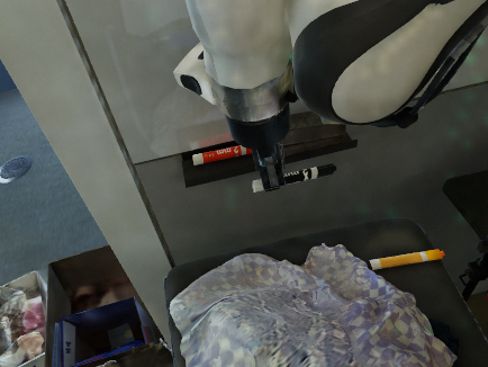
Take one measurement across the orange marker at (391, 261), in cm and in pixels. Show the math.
Physical size: about 9.6 cm
Edges: (371, 265), (427, 255)
Size in pixels = sqrt((427 - 371)^2 + (265 - 255)^2) = 57 px
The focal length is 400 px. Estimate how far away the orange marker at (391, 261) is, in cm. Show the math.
Distance = focal length * physical size / size in pixels = 400 * 9.6 / 57 = 67.4 cm
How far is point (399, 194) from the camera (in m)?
0.957
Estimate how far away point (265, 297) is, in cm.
60.7
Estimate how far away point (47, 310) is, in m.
1.324
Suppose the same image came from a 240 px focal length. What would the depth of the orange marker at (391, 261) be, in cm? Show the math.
Distance = focal length * physical size / size in pixels = 240 * 9.6 / 57 = 40.4 cm
